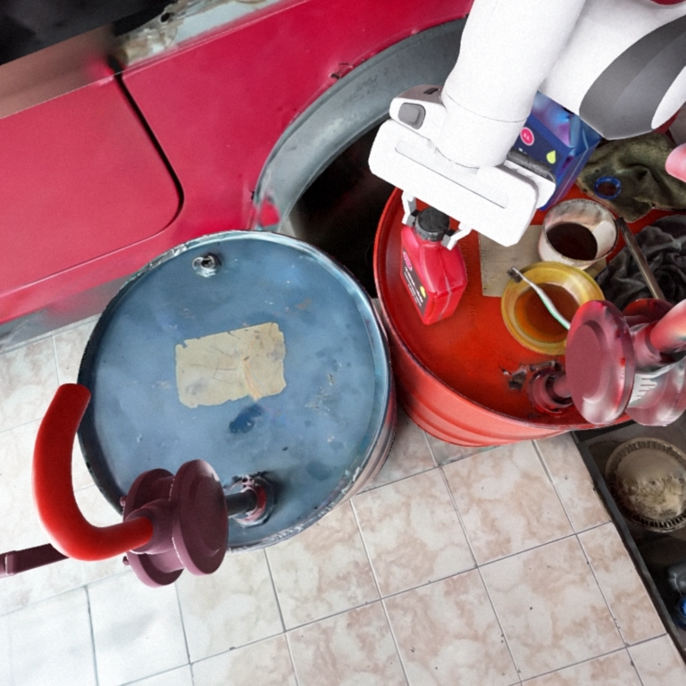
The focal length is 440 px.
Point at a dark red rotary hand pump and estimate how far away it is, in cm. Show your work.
Pixel: (631, 347)
Opposite edges: (606, 300), (606, 424)
Apparent size = 424 - 300 = 124 px
Actual size ≈ 12.6 cm
Distance = focal length · actual size / apparent size = 440 · 12.6 / 124 = 44.7 cm
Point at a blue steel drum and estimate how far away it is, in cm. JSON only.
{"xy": [226, 455], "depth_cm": 74.6}
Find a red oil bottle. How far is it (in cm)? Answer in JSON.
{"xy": [441, 277], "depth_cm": 58.3}
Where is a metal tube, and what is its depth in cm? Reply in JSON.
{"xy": [646, 275], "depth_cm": 68.2}
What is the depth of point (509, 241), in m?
0.488
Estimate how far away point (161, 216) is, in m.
0.964
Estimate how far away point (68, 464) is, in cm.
33.3
